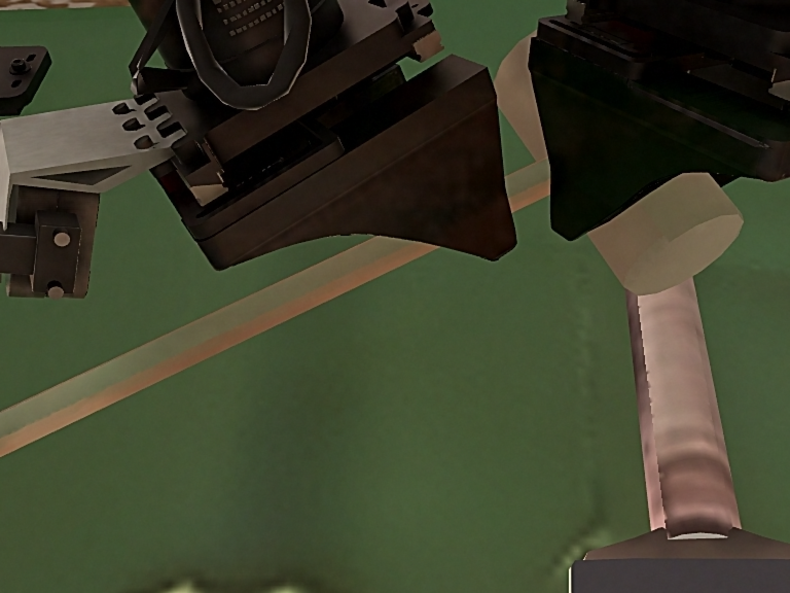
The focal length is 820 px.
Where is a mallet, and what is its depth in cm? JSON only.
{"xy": [177, 352], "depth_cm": 28.6}
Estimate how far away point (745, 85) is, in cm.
29.7
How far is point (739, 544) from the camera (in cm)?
30.5
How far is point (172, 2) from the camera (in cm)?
21.7
